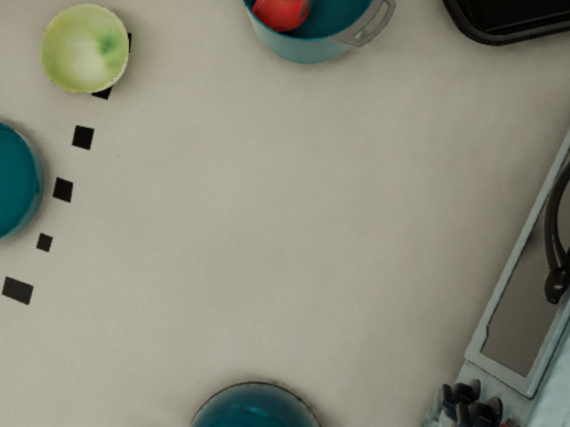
- Does a 35 mm opening suffice to grasp the pale green bowl @ (99, 40) across its width? Yes or no?
- no
